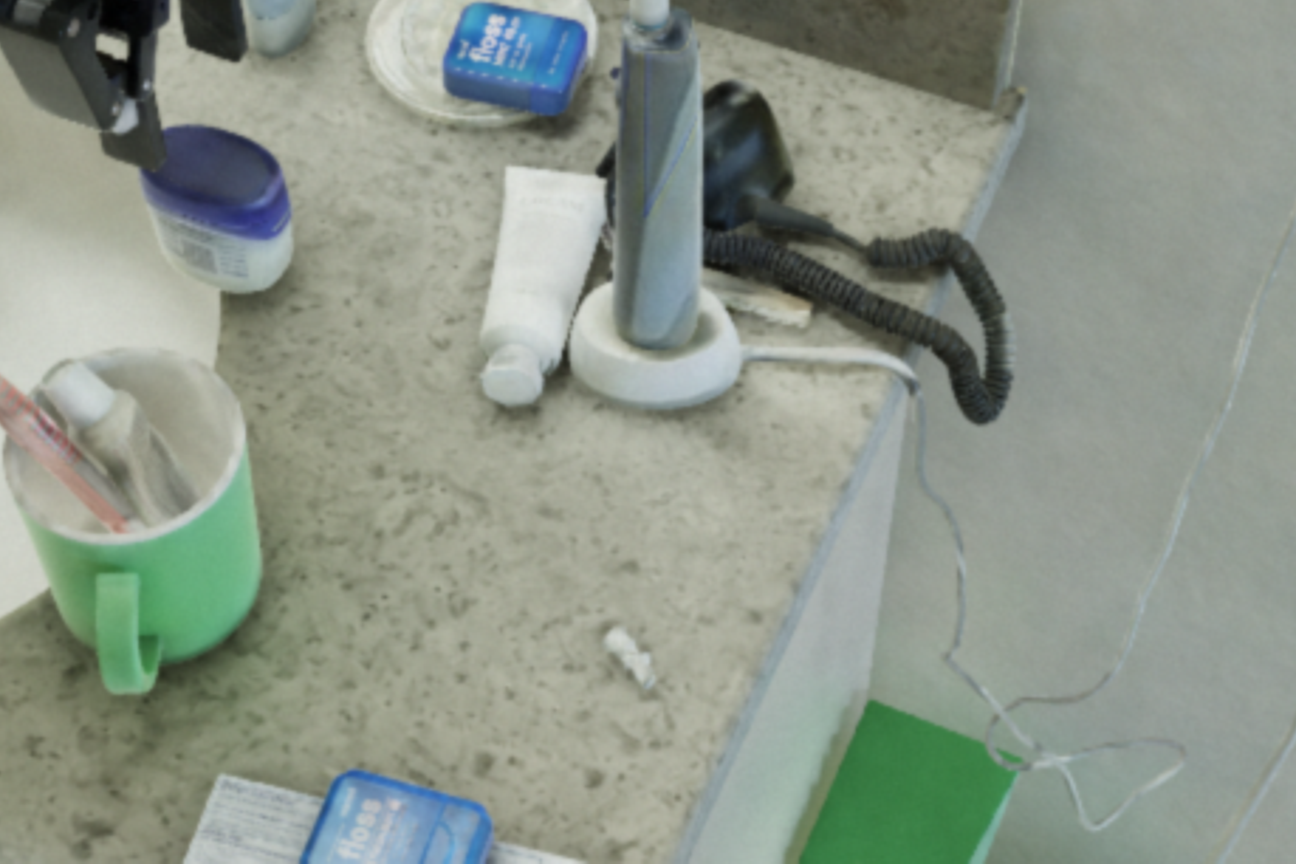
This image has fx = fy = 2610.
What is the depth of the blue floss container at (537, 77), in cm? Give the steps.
Actual span ≈ 5.3 cm
Edge pixels: (449, 45), (581, 71)
Span in pixels = √((581 - 449)² + (71 - 45)²) = 135 px
Distance from the camera = focal length × actual span / span in pixels = 2610 × 5.3 / 135 = 102.5 cm
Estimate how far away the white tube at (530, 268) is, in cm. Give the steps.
Actual span ≈ 3.4 cm
Edge pixels: (494, 263), (584, 277)
Span in pixels = √((584 - 494)² + (277 - 263)²) = 91 px
Distance from the camera = focal length × actual span / span in pixels = 2610 × 3.4 / 91 = 97.5 cm
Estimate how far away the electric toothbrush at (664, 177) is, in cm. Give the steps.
Actual span ≈ 2.9 cm
Edge pixels: (616, 176), (702, 178)
Span in pixels = √((702 - 616)² + (178 - 176)²) = 86 px
Distance from the camera = focal length × actual span / span in pixels = 2610 × 2.9 / 86 = 88.0 cm
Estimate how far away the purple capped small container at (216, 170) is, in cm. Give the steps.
Actual span ≈ 6.2 cm
Edge pixels: (210, 127), (220, 290)
Span in pixels = √((220 - 210)² + (290 - 127)²) = 163 px
Distance from the camera = focal length × actual span / span in pixels = 2610 × 6.2 / 163 = 99.3 cm
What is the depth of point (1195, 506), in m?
1.208
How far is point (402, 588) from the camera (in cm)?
89.8
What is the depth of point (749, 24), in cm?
105.5
